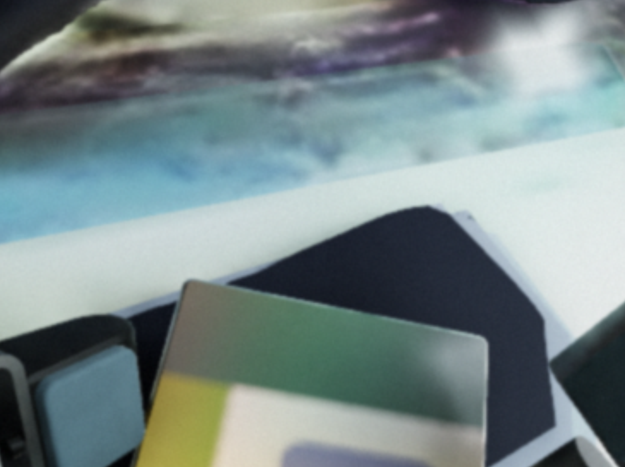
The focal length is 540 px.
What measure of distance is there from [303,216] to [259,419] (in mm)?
97

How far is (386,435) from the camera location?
0.117 m

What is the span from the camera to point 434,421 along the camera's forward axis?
0.120m

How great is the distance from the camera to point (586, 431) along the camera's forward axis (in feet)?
0.548

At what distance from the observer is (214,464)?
109mm

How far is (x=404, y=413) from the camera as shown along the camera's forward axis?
12.0 centimetres

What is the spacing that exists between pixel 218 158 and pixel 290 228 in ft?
0.125

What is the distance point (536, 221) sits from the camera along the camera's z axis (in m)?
0.214

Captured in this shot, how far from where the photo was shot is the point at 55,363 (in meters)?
0.092

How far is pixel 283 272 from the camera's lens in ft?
0.574

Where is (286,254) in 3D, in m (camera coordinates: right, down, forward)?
(-0.008, 0.008, 0.192)

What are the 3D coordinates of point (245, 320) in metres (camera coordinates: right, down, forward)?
(-0.015, 0.021, 0.126)

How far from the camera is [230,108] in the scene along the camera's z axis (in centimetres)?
21.8

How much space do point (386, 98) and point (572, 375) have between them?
15.9 centimetres

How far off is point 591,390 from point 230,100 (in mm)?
170

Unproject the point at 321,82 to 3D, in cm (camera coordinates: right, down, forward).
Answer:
(0.4, -6.0, 23.1)
